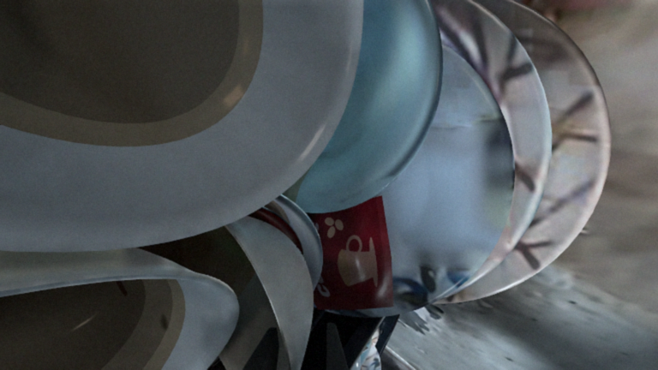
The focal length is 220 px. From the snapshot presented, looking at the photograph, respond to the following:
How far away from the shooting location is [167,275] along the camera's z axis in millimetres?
64

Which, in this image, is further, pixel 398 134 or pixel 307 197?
pixel 307 197

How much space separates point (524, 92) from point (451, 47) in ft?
0.158

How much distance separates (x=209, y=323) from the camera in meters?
0.116

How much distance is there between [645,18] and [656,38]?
0.014 m

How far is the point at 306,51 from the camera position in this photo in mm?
94

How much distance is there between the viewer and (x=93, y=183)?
0.203ft

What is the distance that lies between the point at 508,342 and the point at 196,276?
0.482 meters

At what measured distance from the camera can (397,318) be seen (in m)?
0.543

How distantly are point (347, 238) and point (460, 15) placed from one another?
0.155 meters

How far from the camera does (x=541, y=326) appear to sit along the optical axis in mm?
288

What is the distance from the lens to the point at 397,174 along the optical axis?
12.9 centimetres

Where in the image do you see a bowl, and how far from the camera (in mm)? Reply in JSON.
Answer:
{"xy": [167, 187], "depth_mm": 73}

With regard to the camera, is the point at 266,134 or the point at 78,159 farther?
the point at 266,134

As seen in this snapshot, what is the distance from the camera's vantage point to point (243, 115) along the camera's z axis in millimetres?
97

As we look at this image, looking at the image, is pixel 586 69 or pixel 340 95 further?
pixel 586 69

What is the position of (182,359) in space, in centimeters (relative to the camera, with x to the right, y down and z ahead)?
(-8.2, 9.7, 12.1)

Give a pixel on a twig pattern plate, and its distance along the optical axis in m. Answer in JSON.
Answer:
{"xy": [529, 102], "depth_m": 0.122}

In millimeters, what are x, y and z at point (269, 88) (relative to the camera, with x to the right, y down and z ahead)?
(-27, -44, 99)
